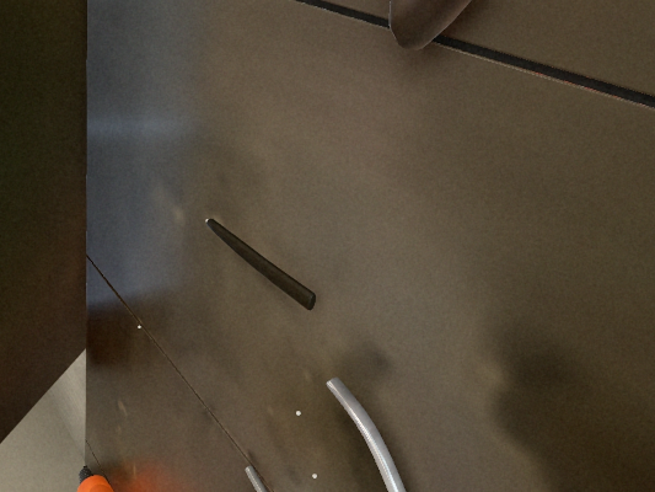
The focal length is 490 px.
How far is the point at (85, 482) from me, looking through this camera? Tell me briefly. Looking through the camera, the point at (85, 482) is about 0.287 m away.
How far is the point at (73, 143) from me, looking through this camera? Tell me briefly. Looking through the camera, the point at (73, 143) is about 0.232 m away.
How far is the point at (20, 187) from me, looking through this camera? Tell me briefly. Looking through the camera, the point at (20, 187) is about 0.204 m away.
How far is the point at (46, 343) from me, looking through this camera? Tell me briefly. Looking through the camera, the point at (46, 343) is about 0.270 m away.
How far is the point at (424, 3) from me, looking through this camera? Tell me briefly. Looking through the camera, the point at (424, 3) is about 0.080 m away.
